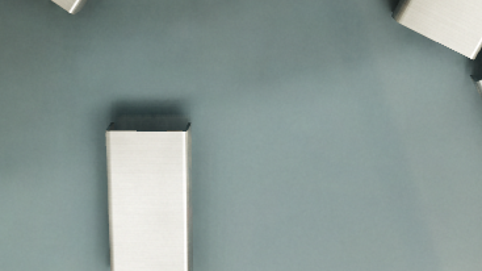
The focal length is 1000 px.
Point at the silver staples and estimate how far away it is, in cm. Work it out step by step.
Pixel: (159, 184)
Edges: (107, 208), (191, 207)
Size in the image = √((191 - 107)² + (208 - 207)²) = 84 px
Physical size ≈ 1.3 cm
Distance from the camera = focal length · physical size / size in the image = 1000 · 1.3 / 84 = 15.5 cm
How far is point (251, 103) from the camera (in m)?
0.158
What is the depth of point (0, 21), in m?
0.160
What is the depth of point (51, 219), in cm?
16.6
